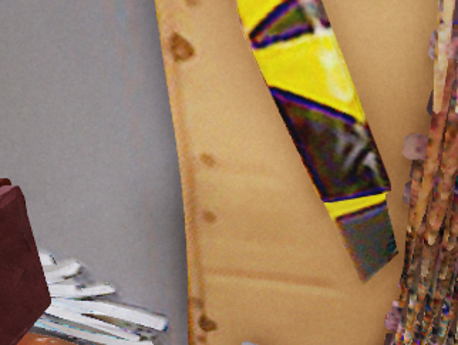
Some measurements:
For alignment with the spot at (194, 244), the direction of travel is left.
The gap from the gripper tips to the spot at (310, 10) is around 70 mm.
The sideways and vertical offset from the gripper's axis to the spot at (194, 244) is 44 mm to the left and 41 mm down.
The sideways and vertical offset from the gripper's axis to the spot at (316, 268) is 2 mm to the left and 49 mm down.
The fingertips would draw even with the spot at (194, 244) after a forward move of 83 mm.
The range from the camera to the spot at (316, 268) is 174 mm.
